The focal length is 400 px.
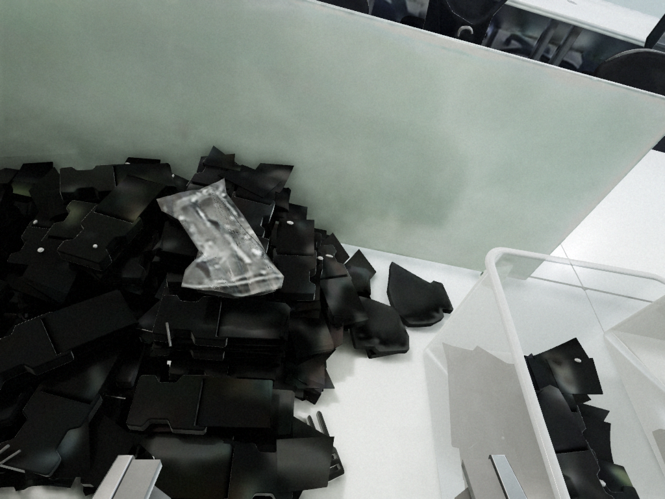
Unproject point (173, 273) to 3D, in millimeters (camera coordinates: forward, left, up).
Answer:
(367, 146, -22)

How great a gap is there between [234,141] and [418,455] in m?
0.394

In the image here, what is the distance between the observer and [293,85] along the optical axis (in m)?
0.406

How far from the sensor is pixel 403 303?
1.698 ft

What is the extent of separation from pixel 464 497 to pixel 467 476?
1.3 centimetres

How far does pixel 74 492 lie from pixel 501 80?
52.7 cm

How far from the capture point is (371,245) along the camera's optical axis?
575 millimetres

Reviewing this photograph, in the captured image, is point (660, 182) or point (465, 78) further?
point (660, 182)

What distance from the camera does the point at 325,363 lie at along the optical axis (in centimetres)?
41.8

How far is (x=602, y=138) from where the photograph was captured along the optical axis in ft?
1.415

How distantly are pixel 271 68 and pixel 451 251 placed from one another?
345mm

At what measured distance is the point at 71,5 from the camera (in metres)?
0.362

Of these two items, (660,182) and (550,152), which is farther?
(660,182)

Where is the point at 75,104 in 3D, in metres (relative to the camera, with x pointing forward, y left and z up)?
(0.435, 0.280, 0.158)

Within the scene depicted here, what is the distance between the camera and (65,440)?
29.2 centimetres

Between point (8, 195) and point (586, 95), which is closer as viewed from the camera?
point (586, 95)

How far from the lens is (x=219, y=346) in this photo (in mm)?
340
